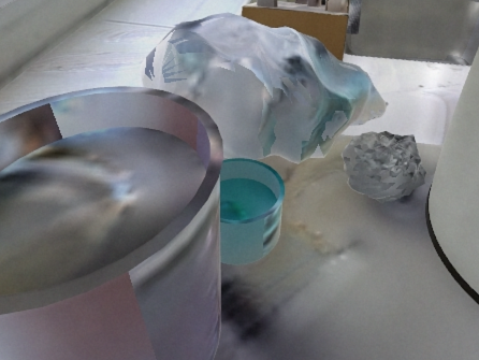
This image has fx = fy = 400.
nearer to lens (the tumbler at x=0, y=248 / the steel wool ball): The tumbler.
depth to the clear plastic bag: 7 inches.
